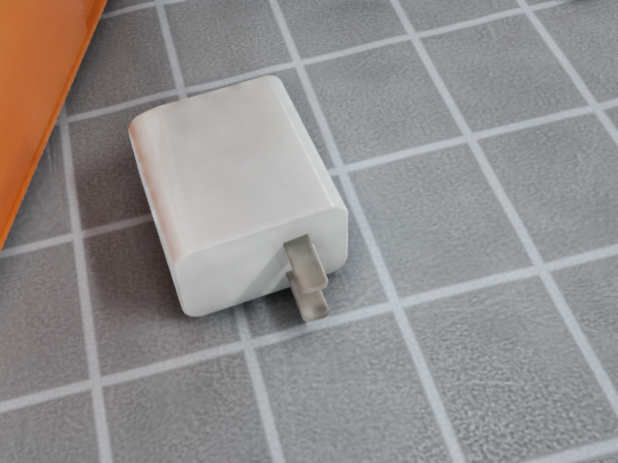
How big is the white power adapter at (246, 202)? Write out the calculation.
Real span ≈ 5.7 cm
Opposite edges: (211, 90), (274, 291)
Span in pixels = √((274 − 211)² + (291 − 90)²) = 211 px
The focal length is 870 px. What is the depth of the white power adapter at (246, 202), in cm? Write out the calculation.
Distance from the camera = focal length × real span ÷ span in pixels = 870 × 5.7 ÷ 211 = 23.5 cm
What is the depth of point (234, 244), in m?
0.20
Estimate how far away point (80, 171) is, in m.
0.26
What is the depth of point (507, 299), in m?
0.22
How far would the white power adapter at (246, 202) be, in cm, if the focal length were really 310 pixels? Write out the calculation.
Distance from the camera = focal length × real span ÷ span in pixels = 310 × 5.7 ÷ 211 = 8.4 cm
